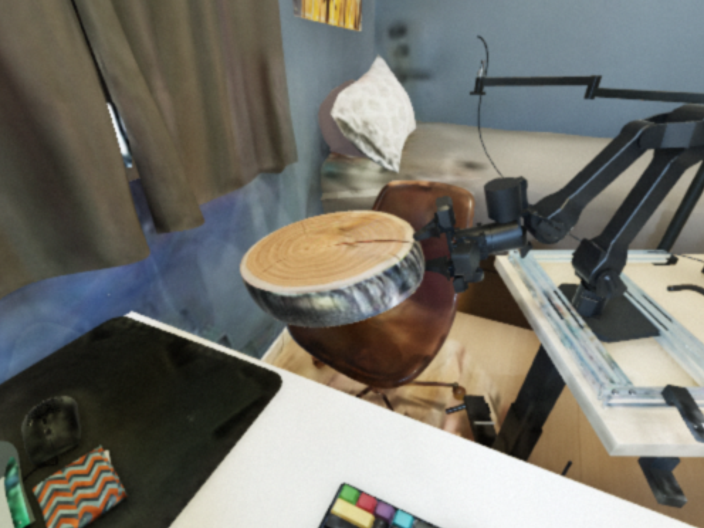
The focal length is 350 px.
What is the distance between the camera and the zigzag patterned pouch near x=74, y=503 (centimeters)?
42.4 cm.
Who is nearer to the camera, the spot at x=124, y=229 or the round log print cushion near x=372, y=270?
The round log print cushion near x=372, y=270.
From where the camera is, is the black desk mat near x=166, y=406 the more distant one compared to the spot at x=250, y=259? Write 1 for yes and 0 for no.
0
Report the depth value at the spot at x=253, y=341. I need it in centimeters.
149.0 cm.
